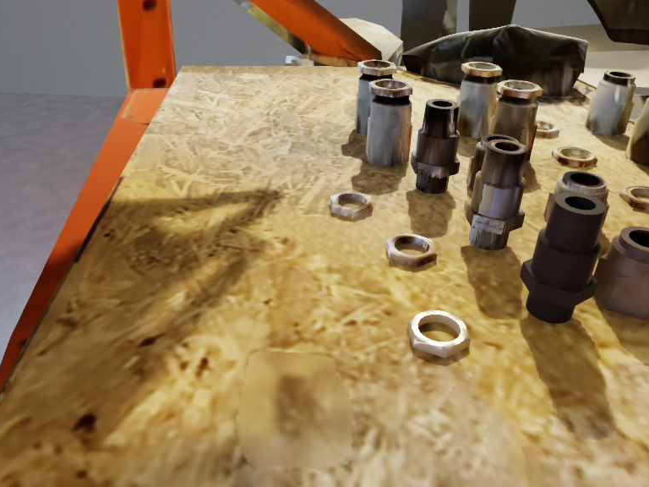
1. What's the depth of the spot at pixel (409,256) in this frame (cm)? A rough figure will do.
26 cm
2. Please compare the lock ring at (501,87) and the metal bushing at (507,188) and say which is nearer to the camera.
the metal bushing
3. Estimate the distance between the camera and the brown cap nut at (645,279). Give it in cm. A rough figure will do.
22 cm
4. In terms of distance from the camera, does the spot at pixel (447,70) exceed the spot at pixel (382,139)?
yes
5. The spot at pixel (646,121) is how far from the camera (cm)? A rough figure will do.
35 cm
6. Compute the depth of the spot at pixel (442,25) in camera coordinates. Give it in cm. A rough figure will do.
75 cm
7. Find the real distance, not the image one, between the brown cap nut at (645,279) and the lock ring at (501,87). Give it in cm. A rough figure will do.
17 cm
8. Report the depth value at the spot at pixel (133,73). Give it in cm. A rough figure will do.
54 cm
